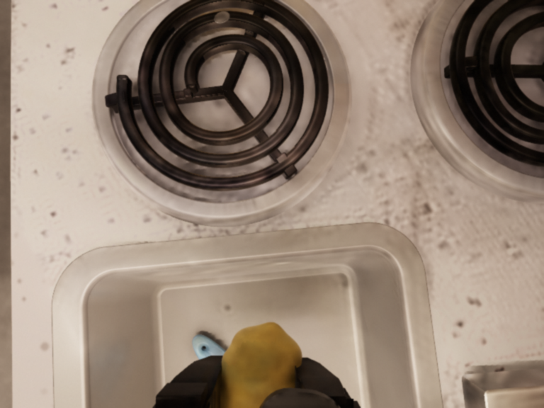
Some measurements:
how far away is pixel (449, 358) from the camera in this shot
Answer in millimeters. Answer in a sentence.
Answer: Pixel (449, 358) appears at a camera distance of 186 mm.
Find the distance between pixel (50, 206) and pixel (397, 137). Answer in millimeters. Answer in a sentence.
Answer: The real-world distance between pixel (50, 206) and pixel (397, 137) is approximately 184 mm.
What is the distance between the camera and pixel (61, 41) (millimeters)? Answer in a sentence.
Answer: Seen from the camera, pixel (61, 41) lies at a depth of 201 mm.
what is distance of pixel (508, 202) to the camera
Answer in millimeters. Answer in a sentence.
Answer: The z-distance from the camera to pixel (508, 202) is 195 mm.
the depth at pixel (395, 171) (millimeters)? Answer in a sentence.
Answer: The range from the camera to pixel (395, 171) is 196 mm.
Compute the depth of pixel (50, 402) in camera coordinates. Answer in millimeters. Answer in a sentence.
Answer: Pixel (50, 402) is at a depth of 180 mm.
